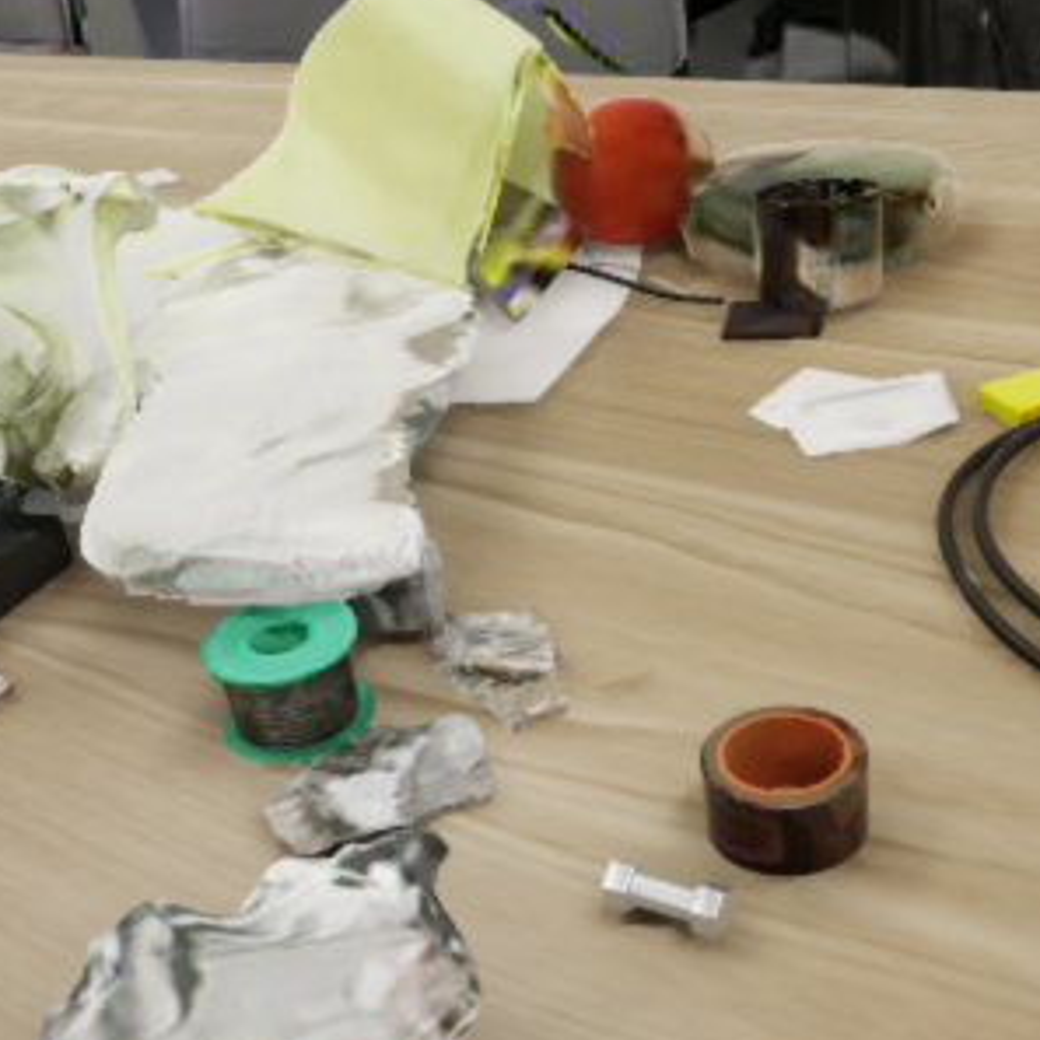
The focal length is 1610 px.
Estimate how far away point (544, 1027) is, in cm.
38.4
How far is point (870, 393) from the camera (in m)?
0.630
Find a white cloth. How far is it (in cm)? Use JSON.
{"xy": [236, 379], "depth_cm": 57.5}
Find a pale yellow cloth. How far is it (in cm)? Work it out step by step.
Location: (428, 148)
Edge pixels: (287, 116), (479, 265)
Span in the image = sqrt((479 - 287)^2 + (265 - 116)^2) = 243 px
Real span ≈ 10.7 cm
Distance = focal length * real span / span in the image = 1610 * 10.7 / 243 = 70.9 cm
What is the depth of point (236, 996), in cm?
33.4
